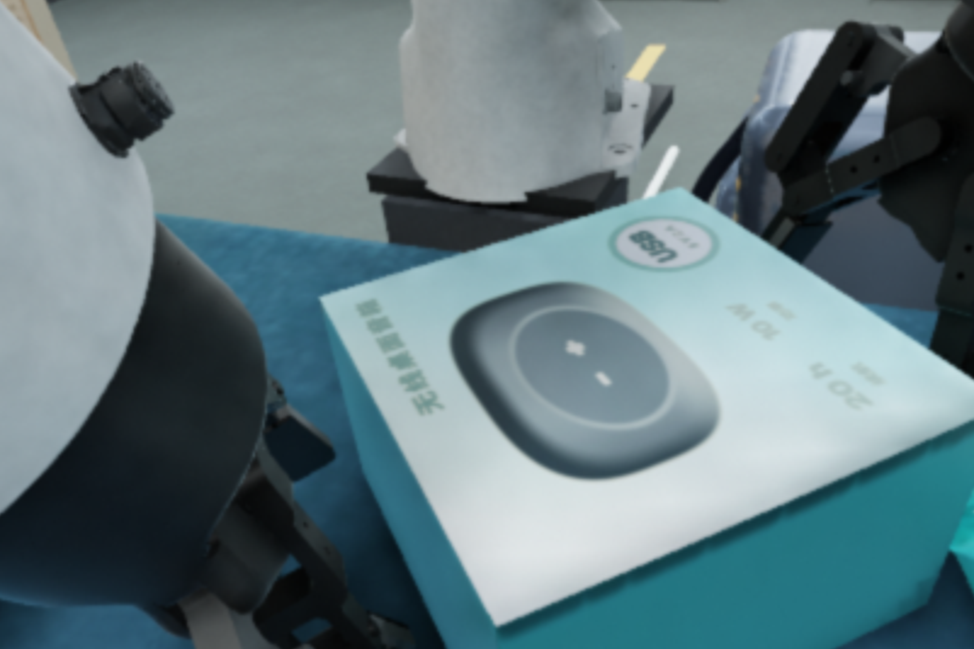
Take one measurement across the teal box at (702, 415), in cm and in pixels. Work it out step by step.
True span ~ 17.6 cm
Endpoints: (403, 557), (893, 325)
Span in the image = sqrt((893 - 403)**2 + (557 - 325)**2) = 542 px
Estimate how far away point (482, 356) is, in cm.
26.7
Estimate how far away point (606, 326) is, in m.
0.273
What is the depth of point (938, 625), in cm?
28.2
